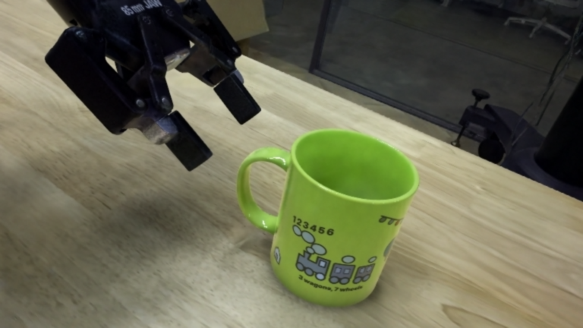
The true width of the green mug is 11.9 cm.
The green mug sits 33.4 cm from the camera.
